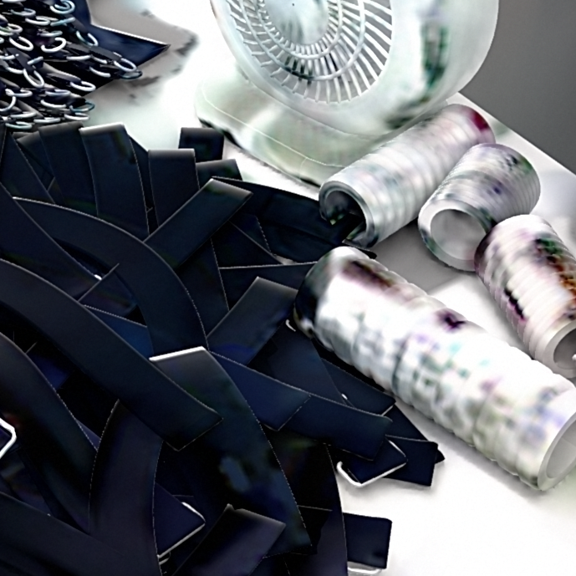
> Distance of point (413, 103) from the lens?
Estimated at 4.2 ft.
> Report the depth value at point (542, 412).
It's roughly 3.4 ft from the lens.
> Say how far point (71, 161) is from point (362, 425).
Roughly 1.2 ft.
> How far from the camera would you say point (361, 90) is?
Around 4.4 ft.
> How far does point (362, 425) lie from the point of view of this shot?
The depth is 3.6 ft.
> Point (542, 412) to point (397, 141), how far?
roughly 1.0 ft
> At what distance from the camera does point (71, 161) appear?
Its depth is about 4.3 ft.
